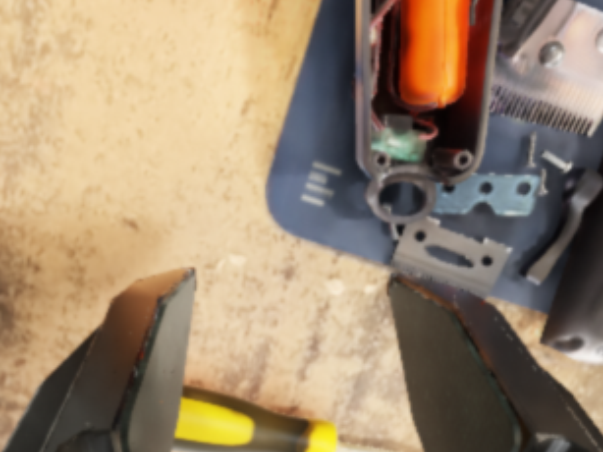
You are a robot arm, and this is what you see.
is the orange battery located at (x=425, y=6) more distant from the lens than the black lever located at (x=574, y=199)
Answer: No
Give an estimate of the distance between pixel (x=499, y=354) and the black lever located at (x=574, y=199). I need it in cm. Digits only.
Answer: 12.4
Is pixel (x=464, y=397) out past 10 cm from the camera?
Answer: No
Need depth of the black ridged block located at (x=517, y=24) from the camera. I need it in cm. Digits only.
Answer: 15.0
Tell me how far into the scene pixel (x=535, y=234) sits, measured from the camera. I need it in cm. Digits only.
Answer: 17.3
Assess if pixel (x=437, y=368) is at a larger distance from the camera than the silver toothed blade located at (x=523, y=79).
Answer: No
